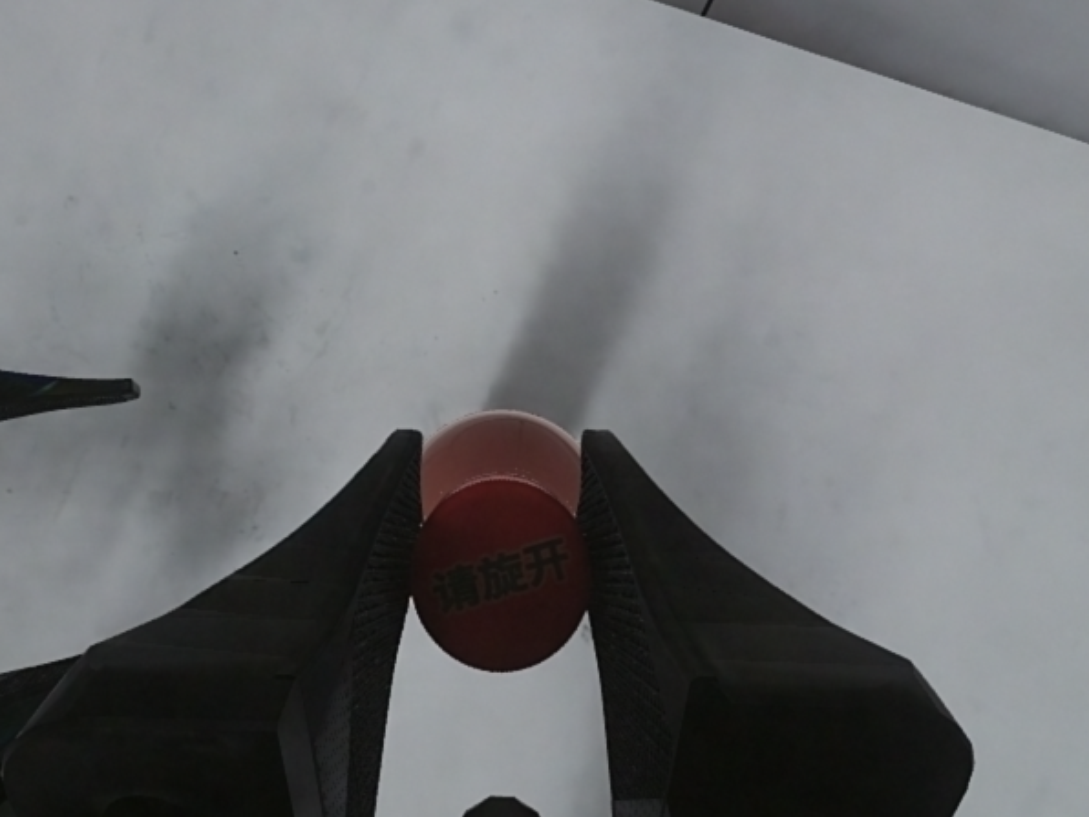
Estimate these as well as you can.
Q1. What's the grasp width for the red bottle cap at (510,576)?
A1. About 29 millimeters, judging by the image.

